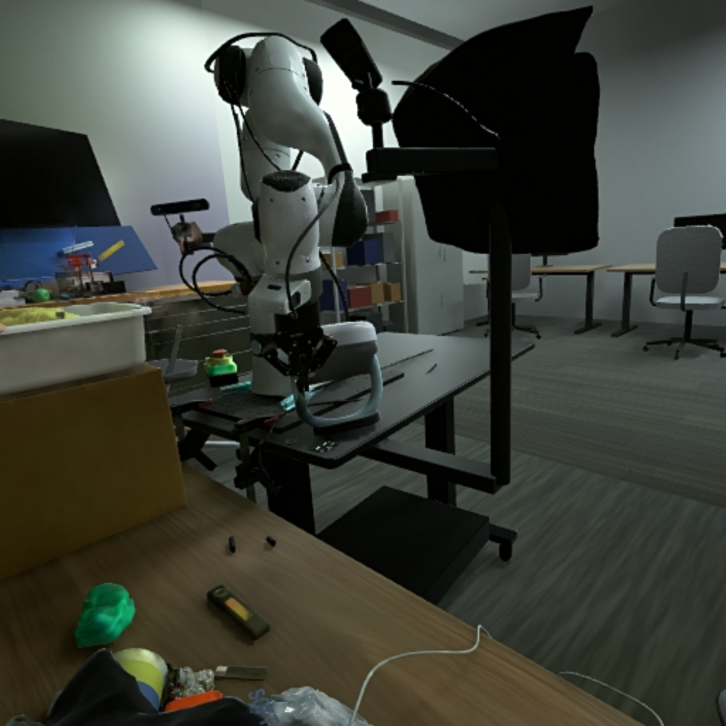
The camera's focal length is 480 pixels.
The estimated depth of the white rounded shell @ x=352, y=335 from the camera is 885 millimeters.
Out of the craft knife @ x=257, y=627 and the white plastic container @ x=61, y=355, closest to the camera is the craft knife.
Measured from the camera, the closer of the point at x=481, y=202 and the point at x=550, y=515 is the point at x=481, y=202.
The depth of the stop button @ x=214, y=370 is 1311 millimeters.
The camera sees the point at x=450, y=555 at a depth of 1467 millimeters.
For the point at x=607, y=672 versus the point at x=706, y=546, closer to the camera is the point at x=607, y=672.
Along the camera's viewing axis, the point at x=199, y=610 is 608 millimeters out.
Taking depth into account, the white rounded shell @ x=352, y=335 and the point at x=706, y=546 are 1678 millimeters apart.
